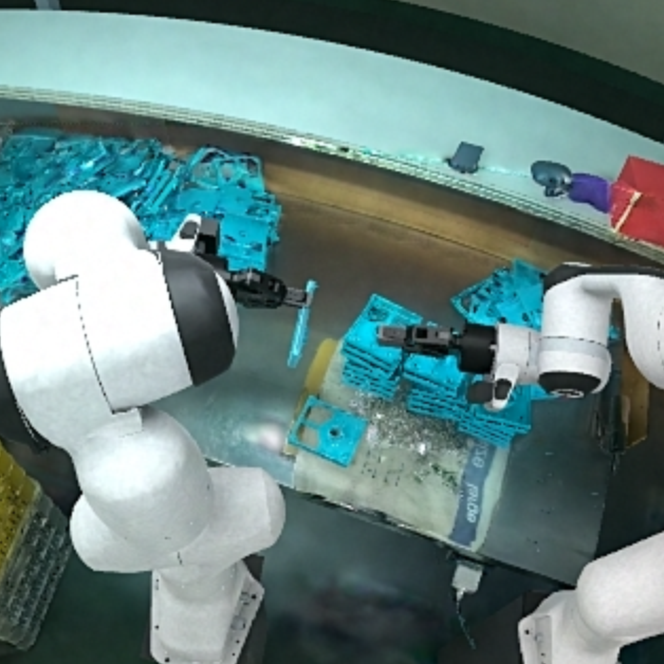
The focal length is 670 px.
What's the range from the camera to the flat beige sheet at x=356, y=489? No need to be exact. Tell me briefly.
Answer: Looks like 1.1 meters.
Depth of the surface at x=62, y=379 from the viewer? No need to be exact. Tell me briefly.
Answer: I'd estimate 0.4 meters.
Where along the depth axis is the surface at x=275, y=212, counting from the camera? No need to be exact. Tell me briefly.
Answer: 1.5 meters from the camera.
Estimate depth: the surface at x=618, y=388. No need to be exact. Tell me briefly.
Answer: The surface at x=618, y=388 sits about 1.3 meters away.
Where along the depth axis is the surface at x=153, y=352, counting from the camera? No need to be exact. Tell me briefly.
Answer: Maybe 0.5 meters.
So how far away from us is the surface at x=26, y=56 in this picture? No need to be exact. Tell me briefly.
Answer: 1.3 meters, roughly.
